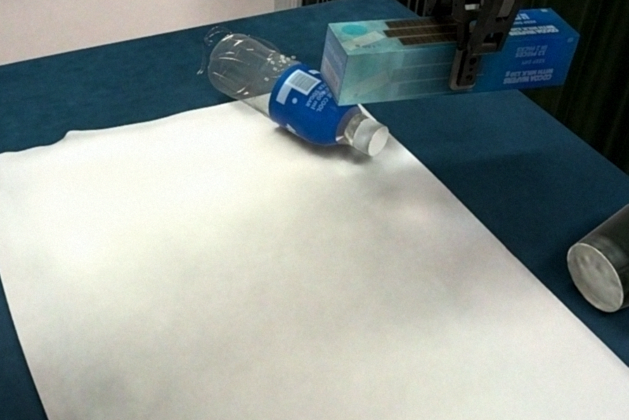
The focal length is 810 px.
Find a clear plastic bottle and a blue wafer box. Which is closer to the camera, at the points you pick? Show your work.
Clear plastic bottle: pixel (268, 69), depth ≈ 79.0 cm
Blue wafer box: pixel (403, 62), depth ≈ 65.8 cm
Compare the depths: 65.8 < 79.0
Closer: blue wafer box
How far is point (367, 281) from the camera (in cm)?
64.8
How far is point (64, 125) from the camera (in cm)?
81.6
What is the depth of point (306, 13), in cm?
101.4
